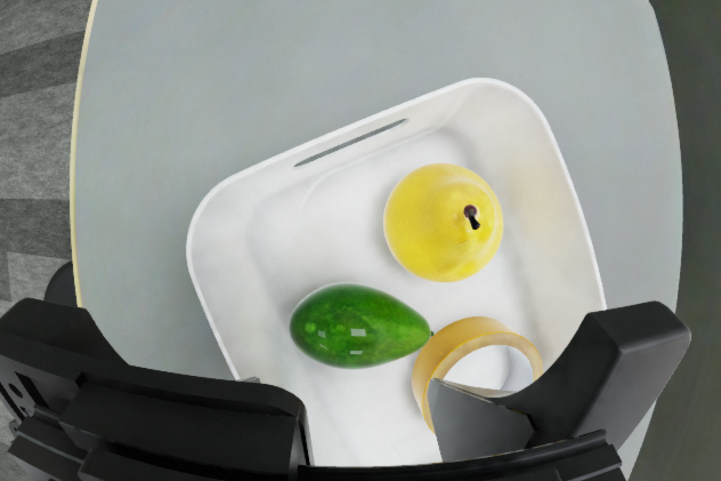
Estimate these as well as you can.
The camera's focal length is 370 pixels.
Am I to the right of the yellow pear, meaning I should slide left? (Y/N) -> N
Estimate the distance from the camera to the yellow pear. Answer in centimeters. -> 17.1 centimetres
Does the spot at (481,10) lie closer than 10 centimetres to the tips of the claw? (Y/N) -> N
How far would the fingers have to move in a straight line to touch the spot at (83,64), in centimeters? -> 33.0 centimetres
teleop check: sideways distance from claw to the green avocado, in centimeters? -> left 0.2 centimetres
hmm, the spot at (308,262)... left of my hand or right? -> left
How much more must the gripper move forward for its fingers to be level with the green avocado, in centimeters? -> 5.5 centimetres
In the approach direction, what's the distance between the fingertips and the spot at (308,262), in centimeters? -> 11.6 centimetres
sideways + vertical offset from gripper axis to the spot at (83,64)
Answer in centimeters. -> left 23.8 centimetres, up 15.2 centimetres
